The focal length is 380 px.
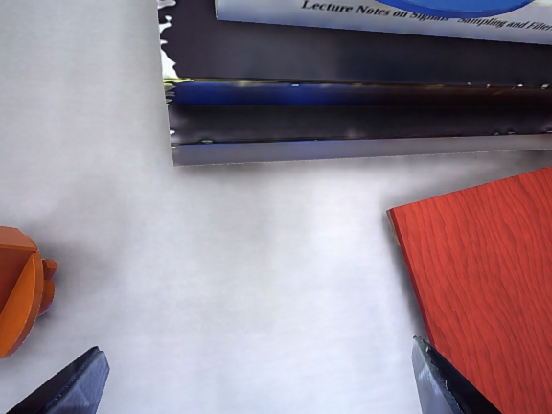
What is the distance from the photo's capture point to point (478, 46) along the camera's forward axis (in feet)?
0.51

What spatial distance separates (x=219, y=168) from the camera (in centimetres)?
17.1

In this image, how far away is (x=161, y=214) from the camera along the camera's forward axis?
0.532 ft

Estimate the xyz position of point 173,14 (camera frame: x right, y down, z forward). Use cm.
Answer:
(-3.3, -6.3, 12.6)

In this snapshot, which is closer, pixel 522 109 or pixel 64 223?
pixel 64 223

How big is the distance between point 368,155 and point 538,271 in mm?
108

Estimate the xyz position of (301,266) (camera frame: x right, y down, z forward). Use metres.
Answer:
(0.012, 0.027, 0.171)

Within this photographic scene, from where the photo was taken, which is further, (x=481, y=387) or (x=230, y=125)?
(x=481, y=387)

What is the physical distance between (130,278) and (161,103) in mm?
76

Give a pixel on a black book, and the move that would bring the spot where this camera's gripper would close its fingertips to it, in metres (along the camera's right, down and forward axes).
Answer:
(241,52), offset (-0.005, -0.094, 0.022)

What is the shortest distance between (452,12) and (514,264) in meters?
0.15

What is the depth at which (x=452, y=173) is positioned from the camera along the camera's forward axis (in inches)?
7.83

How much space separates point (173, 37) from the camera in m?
0.12

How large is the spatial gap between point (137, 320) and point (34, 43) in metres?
0.12

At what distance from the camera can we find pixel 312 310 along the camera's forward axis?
168 mm

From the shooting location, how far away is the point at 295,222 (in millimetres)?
174

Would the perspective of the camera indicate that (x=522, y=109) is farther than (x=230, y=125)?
Yes

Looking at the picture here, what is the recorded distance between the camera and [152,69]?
0.569 feet
